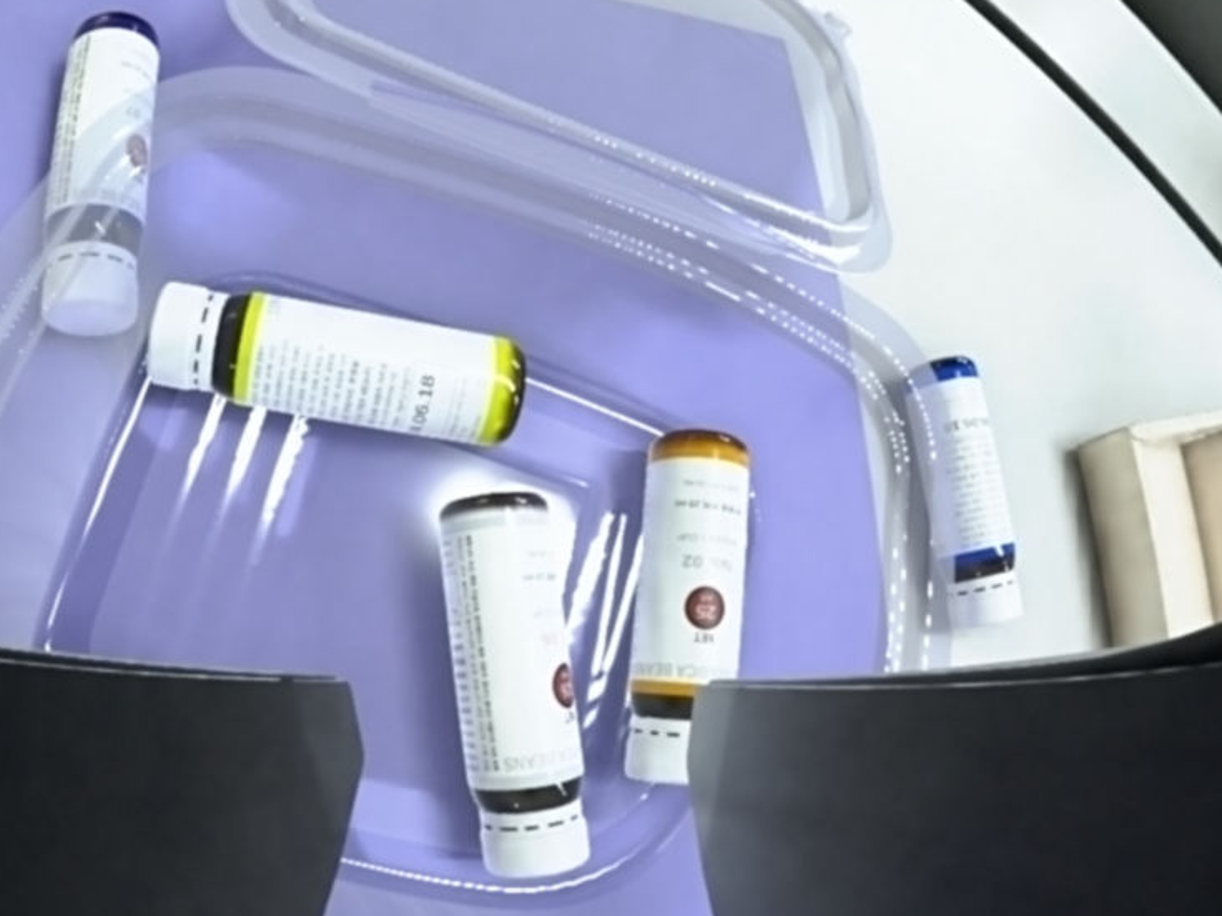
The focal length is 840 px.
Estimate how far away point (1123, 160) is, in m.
0.352
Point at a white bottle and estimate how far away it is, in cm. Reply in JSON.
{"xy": [682, 640], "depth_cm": 16.9}
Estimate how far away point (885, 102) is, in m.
0.292
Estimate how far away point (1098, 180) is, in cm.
33.4
